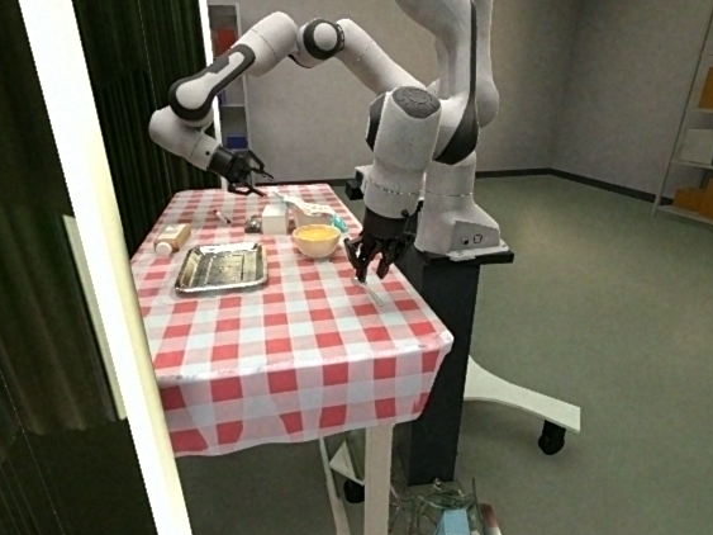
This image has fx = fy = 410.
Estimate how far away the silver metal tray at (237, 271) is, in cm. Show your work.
Physical size ~ 18.4 cm
Opposite edges: (180, 270), (267, 262)
Apparent size = sqrt((267 - 180)**2 + (270 - 262)**2) = 87 px
Distance = focal length * physical size / apparent size = 410 * 18.4 / 87 = 86.7 cm
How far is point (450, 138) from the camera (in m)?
0.643
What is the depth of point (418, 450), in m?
1.166
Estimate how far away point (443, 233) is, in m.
0.934
